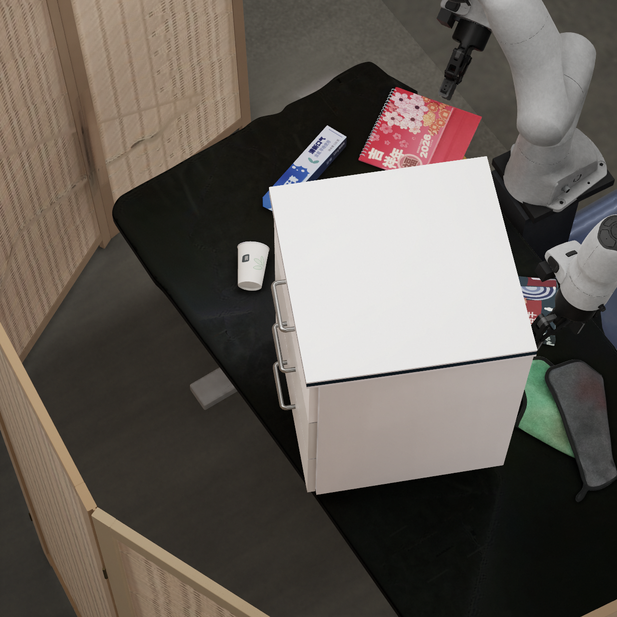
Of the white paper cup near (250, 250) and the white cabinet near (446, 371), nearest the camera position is the white cabinet.
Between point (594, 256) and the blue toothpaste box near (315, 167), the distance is 3.3 ft.
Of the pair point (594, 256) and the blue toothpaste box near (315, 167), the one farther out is the blue toothpaste box near (315, 167).
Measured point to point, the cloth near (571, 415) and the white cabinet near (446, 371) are 2.0 ft apart.
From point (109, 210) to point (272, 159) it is 2.6 ft.
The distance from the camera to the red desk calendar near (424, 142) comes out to 12.8 ft.
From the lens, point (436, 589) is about 11.3 ft away.
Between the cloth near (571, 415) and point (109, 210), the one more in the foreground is the cloth near (571, 415).
